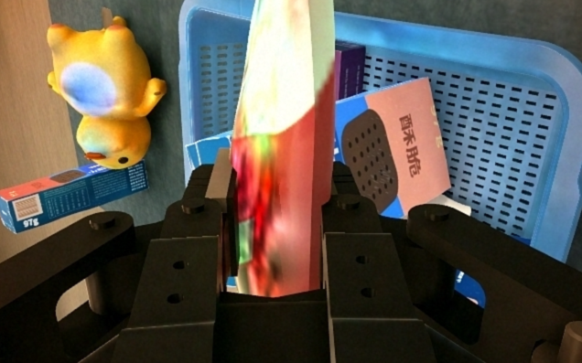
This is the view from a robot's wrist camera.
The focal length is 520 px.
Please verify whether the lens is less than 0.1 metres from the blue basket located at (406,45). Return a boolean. False
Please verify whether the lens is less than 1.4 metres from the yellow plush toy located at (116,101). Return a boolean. True
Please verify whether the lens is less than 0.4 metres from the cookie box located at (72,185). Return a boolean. False
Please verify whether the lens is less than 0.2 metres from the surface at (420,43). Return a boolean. False
